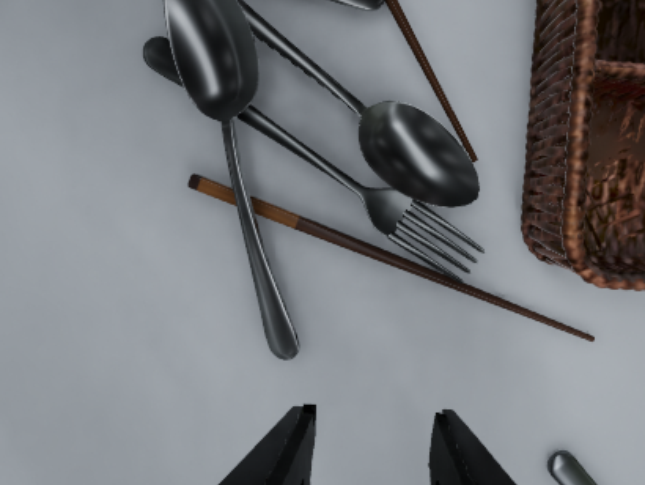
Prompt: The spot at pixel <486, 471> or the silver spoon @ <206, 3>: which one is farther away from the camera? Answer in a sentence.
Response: The silver spoon @ <206, 3> sits farther back.

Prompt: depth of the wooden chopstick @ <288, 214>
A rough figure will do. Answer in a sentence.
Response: I'd say 8 in.

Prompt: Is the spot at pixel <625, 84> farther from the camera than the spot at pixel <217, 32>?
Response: no

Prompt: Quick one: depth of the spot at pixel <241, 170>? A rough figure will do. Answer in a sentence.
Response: Its depth is about 7 in.

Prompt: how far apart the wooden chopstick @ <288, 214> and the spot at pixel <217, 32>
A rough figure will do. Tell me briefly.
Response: Looks like 4 in.

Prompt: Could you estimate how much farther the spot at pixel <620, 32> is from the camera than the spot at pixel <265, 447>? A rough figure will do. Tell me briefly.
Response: Just about 4 in.

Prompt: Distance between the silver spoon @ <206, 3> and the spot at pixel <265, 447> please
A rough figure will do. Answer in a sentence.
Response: The distance is about 7 in.

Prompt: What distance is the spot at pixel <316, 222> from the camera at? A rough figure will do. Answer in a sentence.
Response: It's 8 in away.

